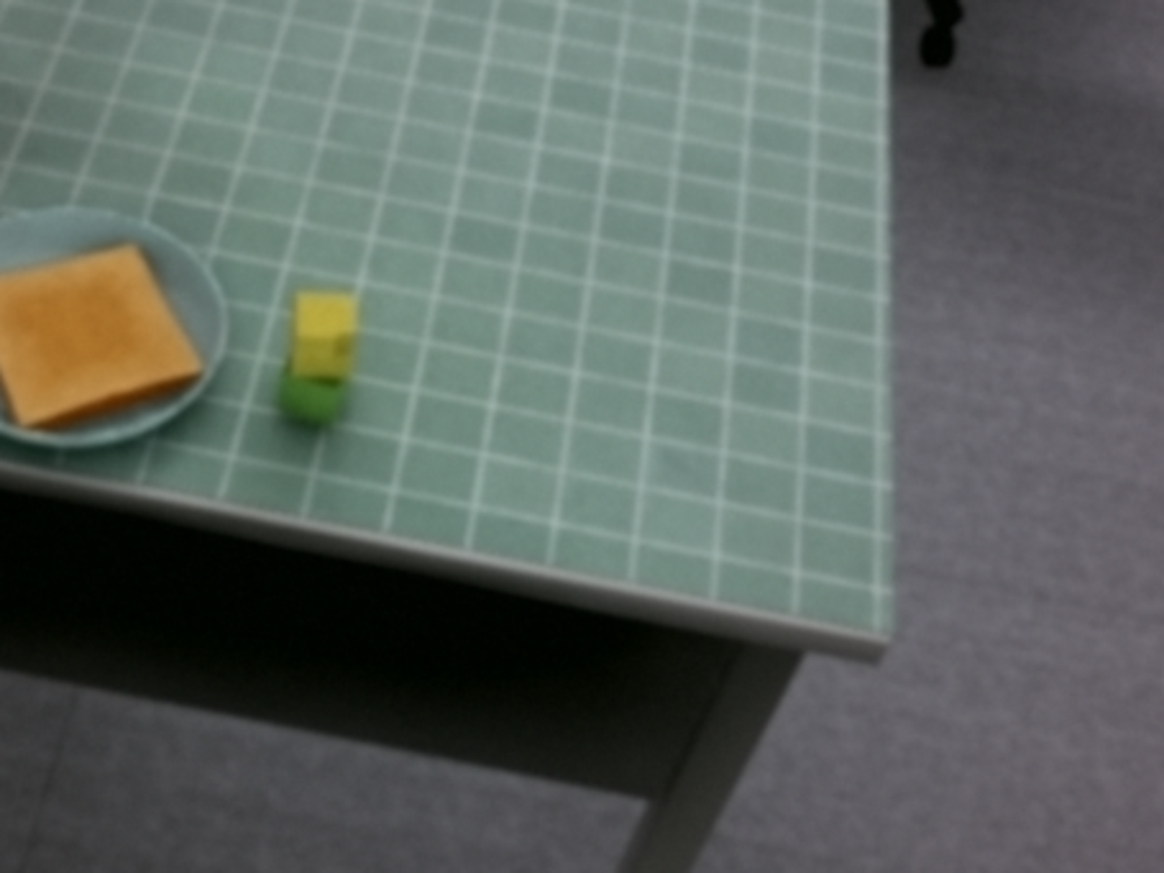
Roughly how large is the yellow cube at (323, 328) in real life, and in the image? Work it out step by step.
Actual span ≈ 4.6 cm
Edges: (323, 294), (323, 375)
Span in the image = 375 − 294 = 81 px
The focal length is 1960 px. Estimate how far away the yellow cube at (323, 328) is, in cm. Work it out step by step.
Distance = focal length × actual span ÷ span in the image = 1960 × 4.6 ÷ 81 = 111.3 cm
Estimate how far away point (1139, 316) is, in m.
2.370
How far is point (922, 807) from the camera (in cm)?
190.1
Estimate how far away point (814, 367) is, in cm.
123.4
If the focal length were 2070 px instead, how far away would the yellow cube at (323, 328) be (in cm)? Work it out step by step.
Distance = focal length × actual span ÷ span in the image = 2070 × 4.6 ÷ 81 = 117.6 cm
